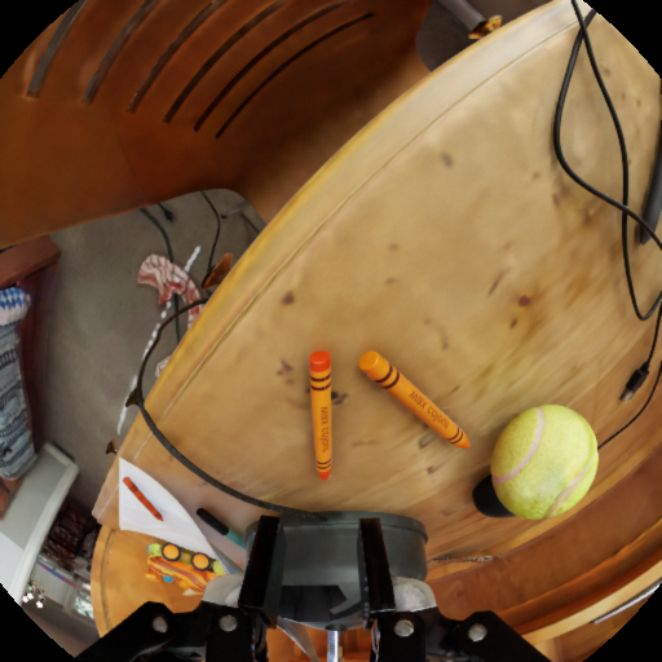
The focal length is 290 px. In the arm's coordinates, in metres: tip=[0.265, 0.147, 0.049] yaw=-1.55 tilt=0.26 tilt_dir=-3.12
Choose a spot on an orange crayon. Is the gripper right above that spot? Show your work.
Orange crayon: pixel (320, 360)
Going straight down, the gripper lands at: (322, 440)
Gap right in the image: about 0.000 m
Gap up in the image: about 0.046 m
Image right, in the arm's axes = (cos(yaw), sin(yaw)) = (cos(-1.55), sin(-1.55)) = (0.021, -1.000)
Image up, in the arm's axes = (-sin(yaw), cos(yaw)) = (1.000, 0.021)
Move = gap right * image right + gap up * image up = 0.000 * (0.021, -1.000) + 0.046 * (1.000, 0.021) = (0.046, 0.001) m
Goal = tip + move = (0.265, 0.147) + (0.046, 0.001) = (0.311, 0.148) m
Length of the move = sqrt(0.046^2 + 0.001^2) = 0.046 m
Lined up (within 0.02 m)? 0.046 >= 0.02, so no
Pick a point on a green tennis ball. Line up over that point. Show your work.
Green tennis ball: pixel (547, 436)
Going straight down, the gripper lands at: (322, 440)
Gap right in the image: about 0.101 m
Gap up in the image: about 0.018 m
Image right, in the arm's axes = (cos(yaw), sin(yaw)) = (cos(-1.55), sin(-1.55)) = (0.021, -1.000)
Image up, in the arm's axes = (-sin(yaw), cos(yaw)) = (1.000, 0.021)
Move = gap right * image right + gap up * image up = 0.101 * (0.021, -1.000) + 0.018 * (1.000, 0.021) = (0.020, -0.101) m
Goal = tip + move = (0.265, 0.147) + (0.020, -0.101) = (0.285, 0.046) m
Length of the move = sqrt(0.020^2 + (-0.101)^2) = 0.103 m
Lined up before moving (within 0.02 m)? 0.103 >= 0.02, so no
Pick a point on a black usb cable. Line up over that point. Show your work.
Black usb cable: pixel (639, 378)
Going straight down, the gripper lands at: (322, 440)
Gap right in the image: about 0.224 m
Gap up in the image: about 0.020 m
Image right, in the arm's axes = (cos(yaw), sin(yaw)) = (cos(-1.55), sin(-1.55)) = (0.021, -1.000)
Image up, in the arm's axes = (-sin(yaw), cos(yaw)) = (1.000, 0.021)
Move = gap right * image right + gap up * image up = 0.224 * (0.021, -1.000) + 0.020 * (1.000, 0.021) = (0.025, -0.224) m
Goal = tip + move = (0.265, 0.147) + (0.025, -0.224) = (0.290, -0.077) m
Length of the move = sqrt(0.025^2 + (-0.224)^2) = 0.225 m
Lined up before moving (within 0.02 m)? 0.225 >= 0.02, so no
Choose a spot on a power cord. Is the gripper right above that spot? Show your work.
Power cord: pixel (303, 512)
Going straight down, the gripper lands at: (322, 440)
Gap right in the image: about -0.014 m
Gap up in the image: about -0.076 m
Image right, in the arm's axes = (cos(yaw), sin(yaw)) = (cos(-1.55), sin(-1.55)) = (0.021, -1.000)
Image up, in the arm's axes = (-sin(yaw), cos(yaw)) = (1.000, 0.021)
Move = gap right * image right + gap up * image up = -0.014 * (0.021, -1.000) + (-0.076) * (1.000, 0.021) = (-0.076, 0.012) m
Goal = tip + move = (0.265, 0.147) + (-0.076, 0.012) = (0.189, 0.159) m
Length of the move = sqrt((-0.076)^2 + 0.012^2) = 0.077 m
Lined up (within 0.02 m)? 0.077 >= 0.02, so no
